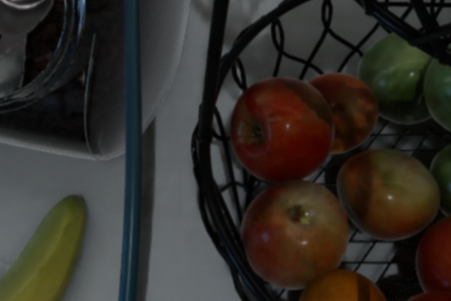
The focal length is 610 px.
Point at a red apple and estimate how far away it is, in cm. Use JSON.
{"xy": [296, 131], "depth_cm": 36.1}
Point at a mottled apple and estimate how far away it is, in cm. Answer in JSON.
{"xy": [382, 180], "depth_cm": 36.7}
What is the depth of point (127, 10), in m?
0.331
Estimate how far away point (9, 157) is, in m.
0.468
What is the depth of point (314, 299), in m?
0.332
